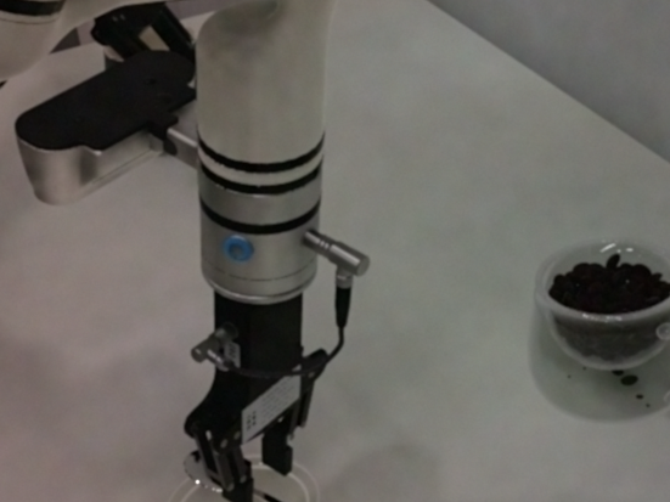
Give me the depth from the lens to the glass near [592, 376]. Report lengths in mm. 868 mm.
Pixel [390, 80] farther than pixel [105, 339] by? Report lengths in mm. 315 mm.
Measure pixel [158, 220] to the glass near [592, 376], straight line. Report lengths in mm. 442 mm.
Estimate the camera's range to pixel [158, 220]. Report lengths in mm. 1189 mm.
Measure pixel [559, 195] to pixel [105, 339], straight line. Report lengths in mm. 361 mm.
